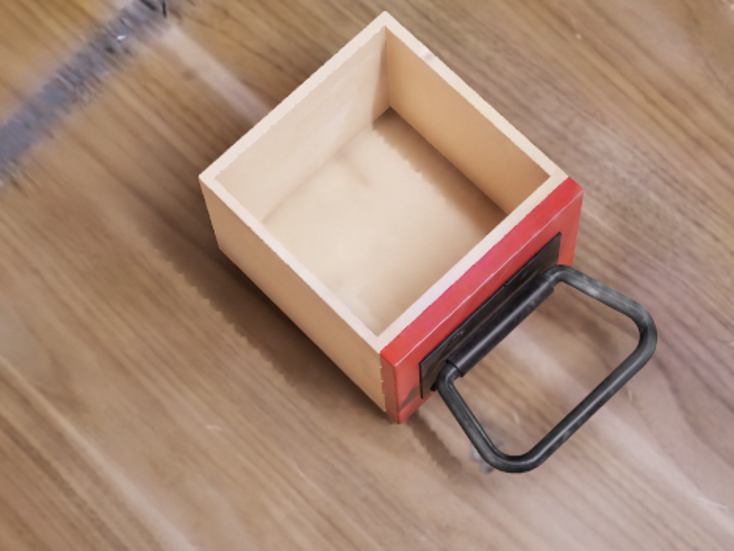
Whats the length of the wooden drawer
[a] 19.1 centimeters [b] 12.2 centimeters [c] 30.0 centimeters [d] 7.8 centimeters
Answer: a
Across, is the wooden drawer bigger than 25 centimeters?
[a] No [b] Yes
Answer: a
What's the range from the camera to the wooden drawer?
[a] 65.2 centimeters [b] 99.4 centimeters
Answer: b
